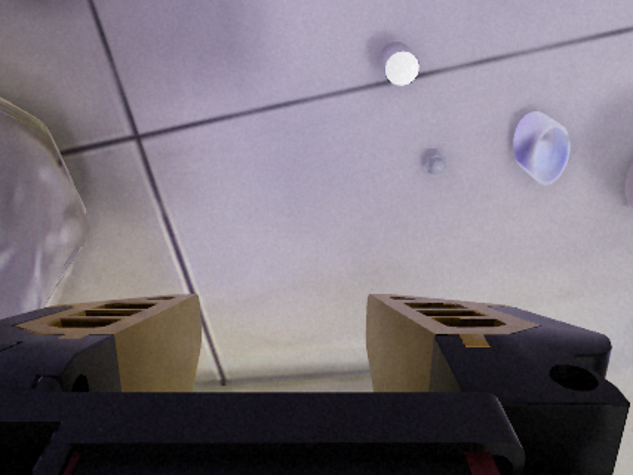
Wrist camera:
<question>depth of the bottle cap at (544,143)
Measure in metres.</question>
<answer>about 0.305 metres</answer>
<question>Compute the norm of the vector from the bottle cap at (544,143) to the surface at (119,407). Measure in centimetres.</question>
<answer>about 28.5 centimetres</answer>
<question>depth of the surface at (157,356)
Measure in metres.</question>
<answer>about 0.111 metres</answer>
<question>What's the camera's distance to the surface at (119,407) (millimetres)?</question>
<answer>about 64 millimetres</answer>
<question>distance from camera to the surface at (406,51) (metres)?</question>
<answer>about 0.263 metres</answer>
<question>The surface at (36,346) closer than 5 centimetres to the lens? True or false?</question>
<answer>false</answer>
